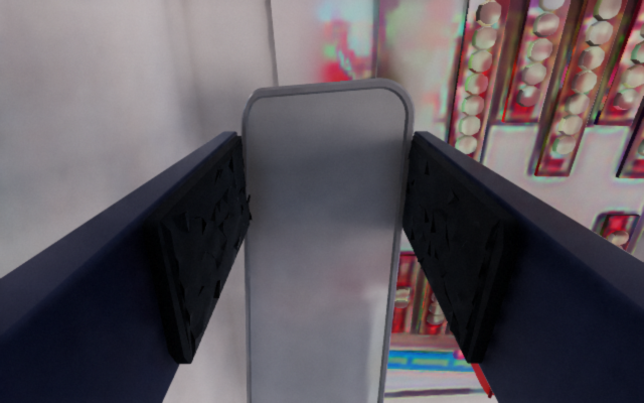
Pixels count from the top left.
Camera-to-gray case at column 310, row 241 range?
10 centimetres
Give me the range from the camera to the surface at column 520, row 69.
13 centimetres
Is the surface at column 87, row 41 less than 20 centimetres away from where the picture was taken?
yes
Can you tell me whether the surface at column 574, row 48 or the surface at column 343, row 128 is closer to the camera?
the surface at column 343, row 128
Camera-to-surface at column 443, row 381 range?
21 centimetres
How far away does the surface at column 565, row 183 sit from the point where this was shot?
15 centimetres
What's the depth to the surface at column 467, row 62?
13 centimetres
